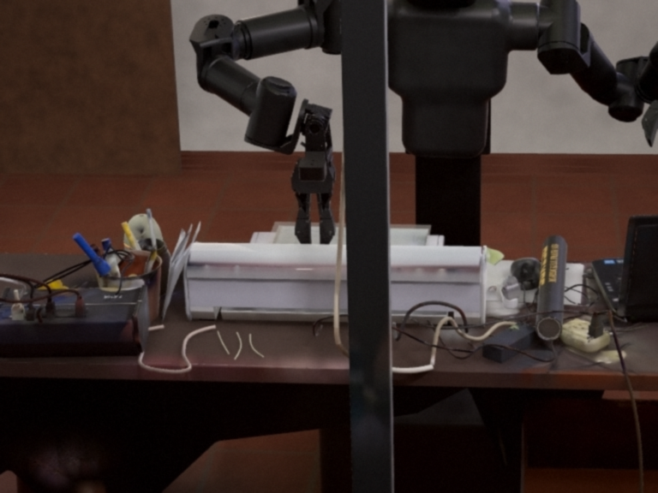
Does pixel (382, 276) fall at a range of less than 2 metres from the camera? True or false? false
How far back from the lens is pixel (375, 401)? approx. 3.00 metres
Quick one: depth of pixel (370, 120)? approx. 2.79 metres
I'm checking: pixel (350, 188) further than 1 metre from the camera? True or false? true
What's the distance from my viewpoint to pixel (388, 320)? approx. 2.94 metres
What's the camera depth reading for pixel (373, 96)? approx. 2.78 metres
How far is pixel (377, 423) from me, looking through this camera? approx. 3.02 metres
